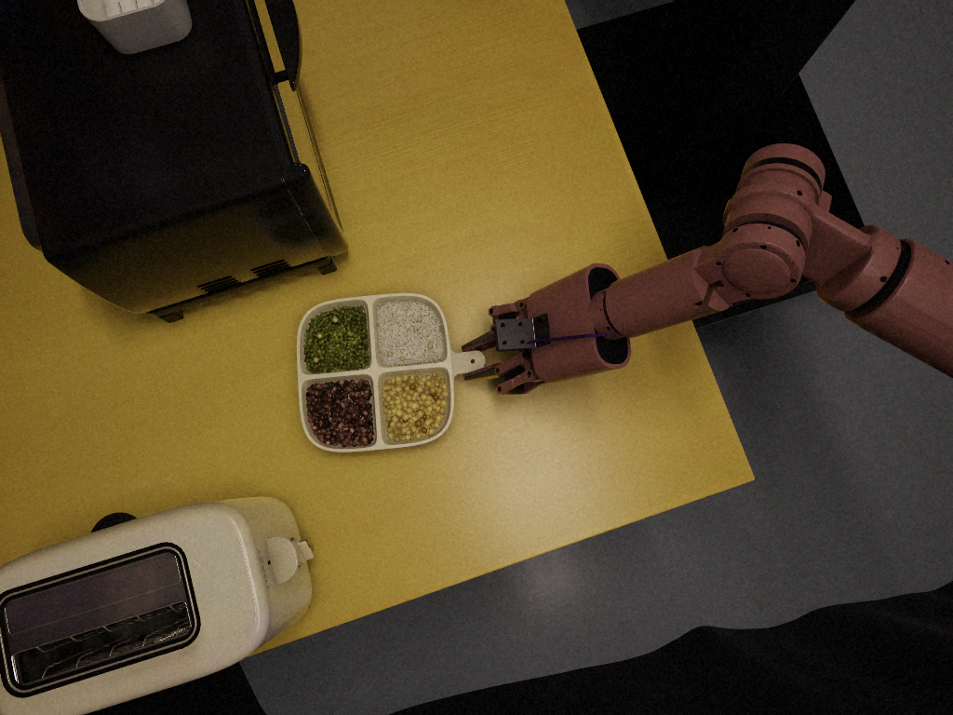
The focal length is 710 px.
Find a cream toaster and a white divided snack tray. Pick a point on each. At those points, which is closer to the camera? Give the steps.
Cream toaster: pixel (238, 573), depth ≈ 56.8 cm
White divided snack tray: pixel (453, 360), depth ≈ 74.0 cm
Depths: 56.8 < 74.0
Closer: cream toaster
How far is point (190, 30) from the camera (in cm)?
60.1
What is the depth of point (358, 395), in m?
0.74
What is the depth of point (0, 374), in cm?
76.1
